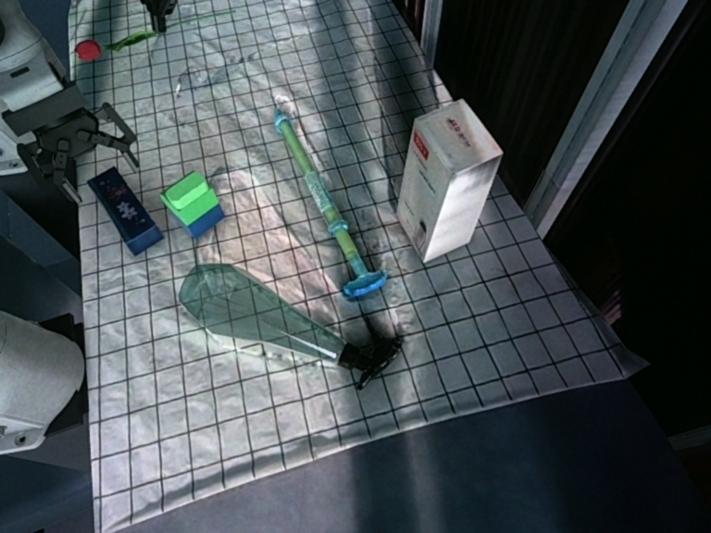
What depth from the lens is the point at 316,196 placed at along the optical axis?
77.9 centimetres

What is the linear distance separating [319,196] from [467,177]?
28.1 centimetres

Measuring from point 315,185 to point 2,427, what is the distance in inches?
21.23

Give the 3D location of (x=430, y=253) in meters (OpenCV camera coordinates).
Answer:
(0.112, -0.020, 0.716)

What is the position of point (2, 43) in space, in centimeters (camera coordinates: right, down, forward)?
(-40.2, -25.4, 54.0)

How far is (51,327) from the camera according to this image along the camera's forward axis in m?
0.695

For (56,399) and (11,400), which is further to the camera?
(56,399)

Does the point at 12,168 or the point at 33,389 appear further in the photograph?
the point at 12,168

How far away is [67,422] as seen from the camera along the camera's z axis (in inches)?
24.72

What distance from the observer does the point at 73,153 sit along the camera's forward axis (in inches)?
26.28

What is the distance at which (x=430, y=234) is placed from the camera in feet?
2.203

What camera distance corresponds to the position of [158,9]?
2.975ft

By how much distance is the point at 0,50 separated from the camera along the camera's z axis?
54.4 centimetres

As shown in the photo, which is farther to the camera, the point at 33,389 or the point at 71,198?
the point at 71,198

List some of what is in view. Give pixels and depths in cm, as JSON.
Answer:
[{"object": "dark blue box", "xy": [137, 222], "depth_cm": 74.8}, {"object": "green blue block", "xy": [188, 200], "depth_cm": 70.7}, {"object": "red tulip", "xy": [82, 49], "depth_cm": 89.8}, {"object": "white box", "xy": [453, 205], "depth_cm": 61.7}]

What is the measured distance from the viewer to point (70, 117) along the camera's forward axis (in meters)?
0.625

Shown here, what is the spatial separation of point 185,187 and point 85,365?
0.293m

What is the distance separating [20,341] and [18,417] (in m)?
0.097
